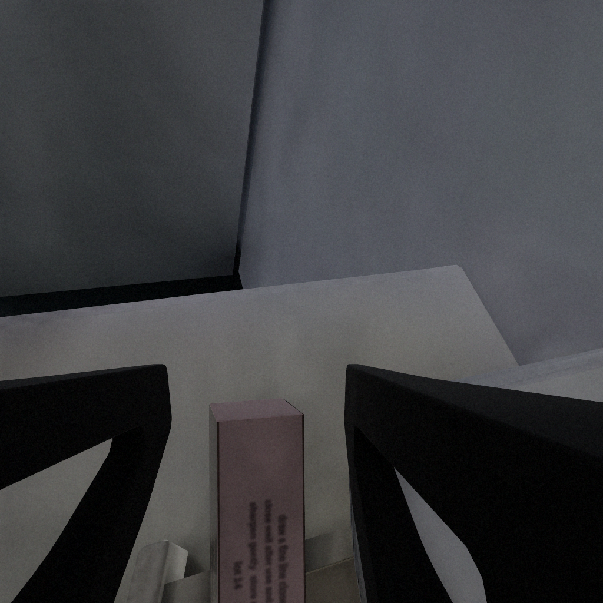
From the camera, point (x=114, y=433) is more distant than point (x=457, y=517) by 3.2 cm.
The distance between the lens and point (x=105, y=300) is 107.1 cm.
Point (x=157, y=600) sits 10.4 cm from the camera.
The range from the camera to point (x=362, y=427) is 6.5 cm.
